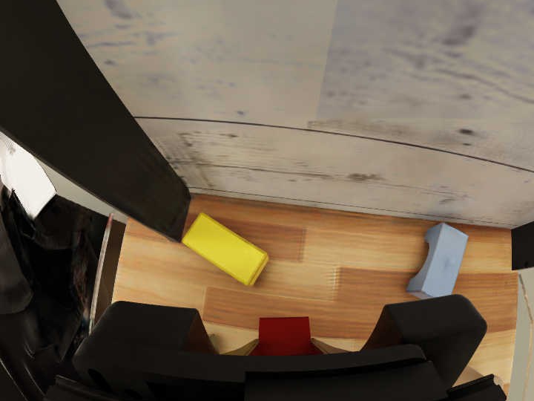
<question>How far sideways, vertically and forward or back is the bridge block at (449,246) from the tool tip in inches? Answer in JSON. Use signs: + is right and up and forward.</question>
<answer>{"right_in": 5.4, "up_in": 0.7, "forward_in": 2.6}</answer>
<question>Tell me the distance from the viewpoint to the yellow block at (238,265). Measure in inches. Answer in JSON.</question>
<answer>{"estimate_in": 7.8}</answer>
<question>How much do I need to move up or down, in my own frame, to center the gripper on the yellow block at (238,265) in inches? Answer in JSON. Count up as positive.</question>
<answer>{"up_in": 0.5}</answer>
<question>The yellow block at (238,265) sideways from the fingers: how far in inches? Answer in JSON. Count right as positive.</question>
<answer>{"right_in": -1.2}</answer>
